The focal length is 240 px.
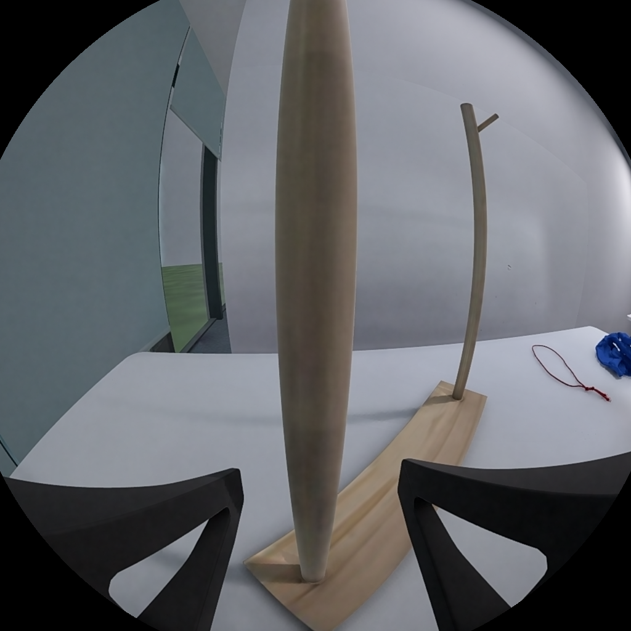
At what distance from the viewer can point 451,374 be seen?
365mm

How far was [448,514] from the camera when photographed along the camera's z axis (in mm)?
139

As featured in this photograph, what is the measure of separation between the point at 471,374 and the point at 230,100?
3.380 ft

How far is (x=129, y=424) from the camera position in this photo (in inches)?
9.14

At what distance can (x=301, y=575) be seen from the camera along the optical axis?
9.3 centimetres

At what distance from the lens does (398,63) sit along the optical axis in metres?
0.544

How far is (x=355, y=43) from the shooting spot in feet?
1.654

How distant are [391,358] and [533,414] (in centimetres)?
27.7

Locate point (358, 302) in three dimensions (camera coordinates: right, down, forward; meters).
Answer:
(0.150, -0.044, 0.830)

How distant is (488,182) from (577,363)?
0.795 metres

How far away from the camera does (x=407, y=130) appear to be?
653 millimetres

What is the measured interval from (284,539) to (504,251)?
1.212 m

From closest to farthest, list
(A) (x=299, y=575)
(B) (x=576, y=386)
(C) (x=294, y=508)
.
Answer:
(C) (x=294, y=508) → (A) (x=299, y=575) → (B) (x=576, y=386)

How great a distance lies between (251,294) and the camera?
780 millimetres

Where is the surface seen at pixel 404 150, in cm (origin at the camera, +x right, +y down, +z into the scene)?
(31.4, -58.3, 67.7)

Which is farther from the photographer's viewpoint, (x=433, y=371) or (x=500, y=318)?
(x=500, y=318)

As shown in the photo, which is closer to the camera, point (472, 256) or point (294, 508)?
point (294, 508)

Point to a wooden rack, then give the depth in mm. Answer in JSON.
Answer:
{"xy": [354, 552], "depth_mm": 110}
